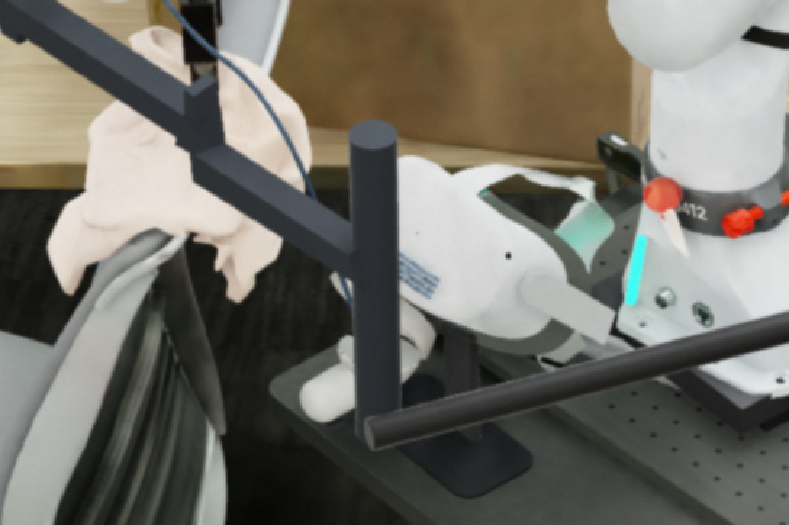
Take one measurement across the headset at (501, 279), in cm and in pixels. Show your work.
True size ≈ 15.0 cm
Endpoints: (494, 350), (513, 166)
Apparent size = sqrt((513 - 494)^2 + (350 - 166)^2) = 185 px
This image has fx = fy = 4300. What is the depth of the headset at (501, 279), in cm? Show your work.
Depth = focal length * true size / apparent size = 4300 * 15.0 / 185 = 348.6 cm
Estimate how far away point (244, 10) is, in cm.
360.4
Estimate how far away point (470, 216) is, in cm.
340.9
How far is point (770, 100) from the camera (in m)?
3.450
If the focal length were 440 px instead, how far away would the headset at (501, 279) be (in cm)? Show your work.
Depth = focal length * true size / apparent size = 440 * 15.0 / 185 = 35.7 cm
